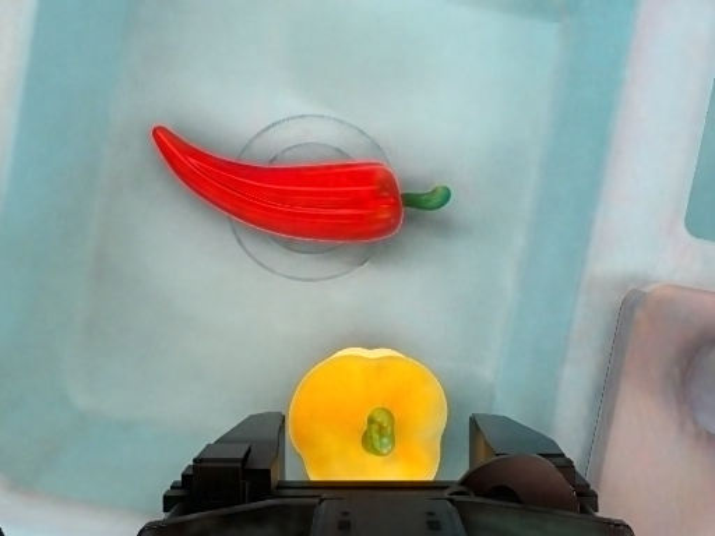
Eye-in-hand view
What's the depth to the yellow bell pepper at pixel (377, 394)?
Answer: 19.8cm
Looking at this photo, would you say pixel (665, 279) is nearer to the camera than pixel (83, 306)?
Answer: Yes
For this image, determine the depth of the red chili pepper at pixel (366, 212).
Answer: 21.6cm
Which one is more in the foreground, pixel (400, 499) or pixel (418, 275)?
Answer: Pixel (400, 499)
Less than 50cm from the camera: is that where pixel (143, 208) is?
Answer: Yes
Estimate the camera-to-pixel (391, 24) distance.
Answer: 23.9cm
